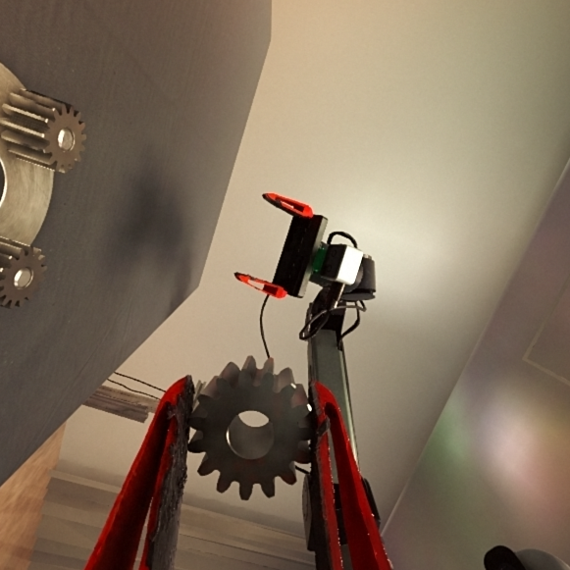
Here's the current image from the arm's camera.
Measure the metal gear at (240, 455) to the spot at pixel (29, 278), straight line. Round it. approx 19 centimetres
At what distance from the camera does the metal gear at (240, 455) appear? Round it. That's 10 centimetres.
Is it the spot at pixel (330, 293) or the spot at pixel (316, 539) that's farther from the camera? Probably the spot at pixel (330, 293).
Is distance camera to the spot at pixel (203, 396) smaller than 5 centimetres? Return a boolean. False
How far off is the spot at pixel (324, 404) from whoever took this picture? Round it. Roughly 11 centimetres from the viewpoint.
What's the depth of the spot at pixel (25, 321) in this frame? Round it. Looks like 26 centimetres.
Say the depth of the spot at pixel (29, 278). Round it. Close to 20 centimetres.
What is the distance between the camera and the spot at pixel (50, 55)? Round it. Its depth is about 20 centimetres.
